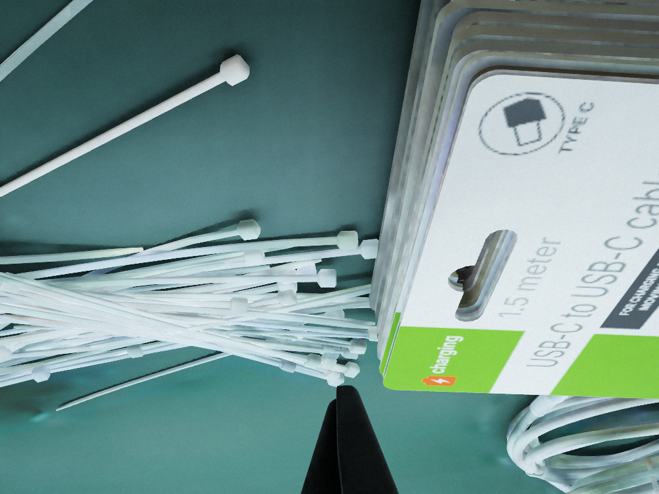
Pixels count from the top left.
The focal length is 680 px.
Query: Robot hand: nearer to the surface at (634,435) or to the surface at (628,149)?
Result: The surface at (628,149)
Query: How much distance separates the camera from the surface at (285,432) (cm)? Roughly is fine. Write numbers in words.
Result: Twenty-six centimetres
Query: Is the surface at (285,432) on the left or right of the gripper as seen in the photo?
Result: Left
